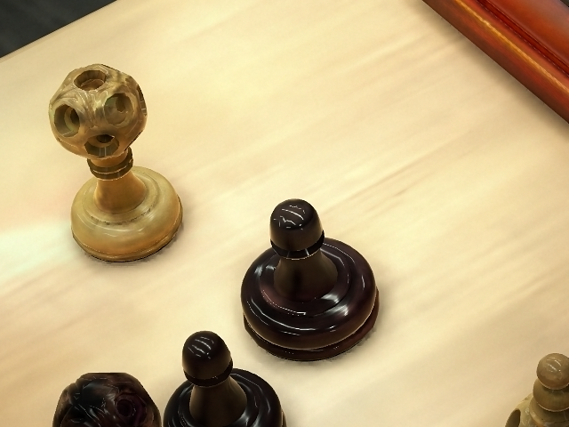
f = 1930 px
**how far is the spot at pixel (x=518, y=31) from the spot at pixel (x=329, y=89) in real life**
Somewhere around 59 mm.

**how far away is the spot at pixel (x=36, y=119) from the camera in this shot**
It's about 582 mm away.

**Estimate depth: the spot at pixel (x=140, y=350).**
513 mm or so.

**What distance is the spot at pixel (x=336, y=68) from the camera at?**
The spot at pixel (x=336, y=68) sits about 580 mm away.

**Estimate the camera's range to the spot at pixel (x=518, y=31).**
Roughly 560 mm from the viewpoint.

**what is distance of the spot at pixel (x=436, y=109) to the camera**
It's about 562 mm away.

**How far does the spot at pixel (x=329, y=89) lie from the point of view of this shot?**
Around 574 mm.

